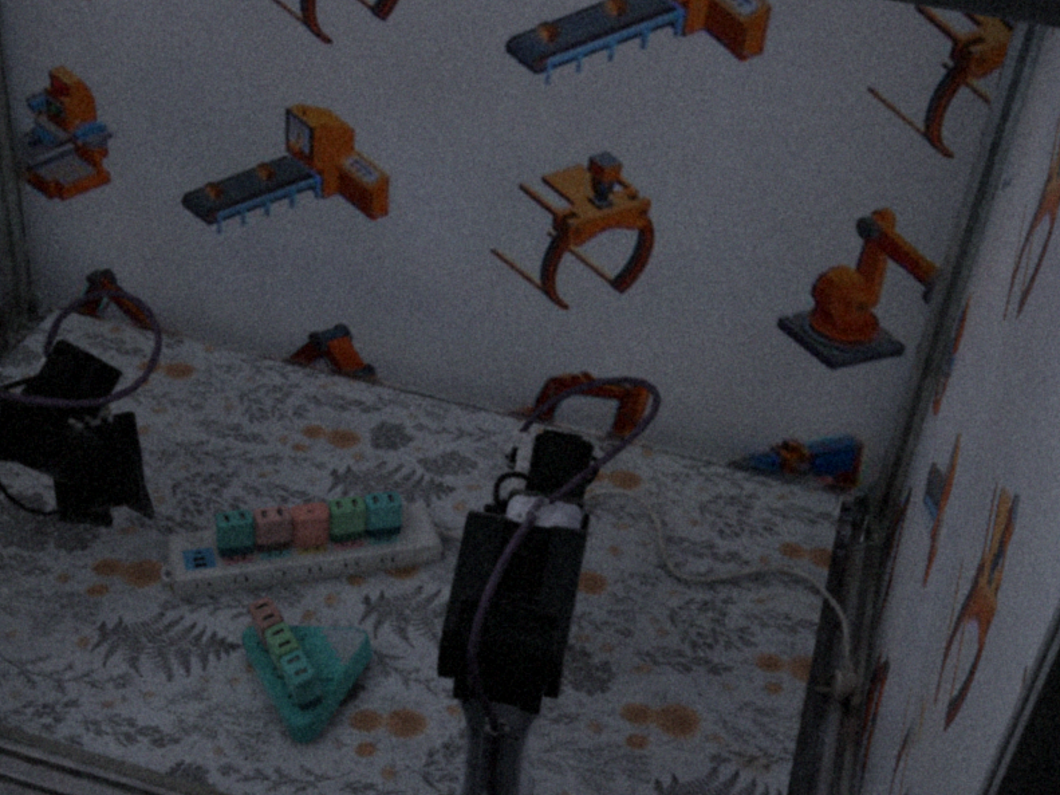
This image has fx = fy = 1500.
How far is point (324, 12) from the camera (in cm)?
175.1
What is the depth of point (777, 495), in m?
1.867
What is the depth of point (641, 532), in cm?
179.5
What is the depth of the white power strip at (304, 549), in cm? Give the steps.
True size ≈ 32.2 cm
Edges: (160, 568), (441, 531)
Size in pixels = √((441 − 160)² + (568 − 531)²) = 283 px
Distance = focal length × true size / size in pixels = 1500 × 32.2 / 283 = 170.7 cm
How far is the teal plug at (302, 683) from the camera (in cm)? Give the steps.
True size ≈ 5.9 cm
Edges: (288, 654), (314, 706)
Size in pixels = √((314 − 288)² + (706 − 654)²) = 58 px
Distance = focal length × true size / size in pixels = 1500 × 5.9 / 58 = 152.6 cm
